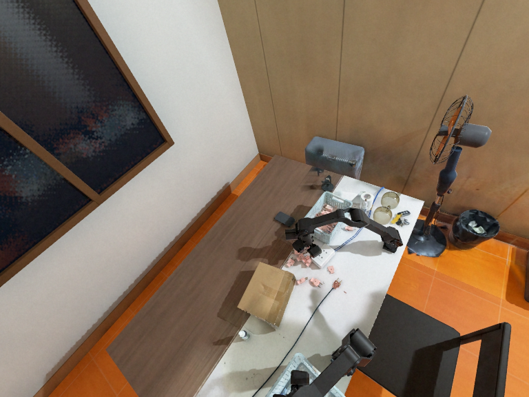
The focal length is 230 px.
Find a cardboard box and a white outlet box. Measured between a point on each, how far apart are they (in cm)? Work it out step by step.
Cardboard box: at (264, 296), depth: about 113.1 cm
White outlet box: at (329, 251), depth: about 126.0 cm
Offset in the image plane: about 40.6 cm
Depth offset = 126.0 - 113.1 = 12.9 cm
Total distance = sqrt(offset in the image plane^2 + depth offset^2) = sqrt(40.6^2 + 12.9^2) = 42.6 cm
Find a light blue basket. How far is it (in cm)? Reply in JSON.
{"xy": [320, 205], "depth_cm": 141.3}
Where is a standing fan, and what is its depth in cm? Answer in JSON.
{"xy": [423, 238], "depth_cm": 191.1}
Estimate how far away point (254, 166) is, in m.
2.920
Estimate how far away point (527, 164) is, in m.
1.367
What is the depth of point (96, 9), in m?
1.220
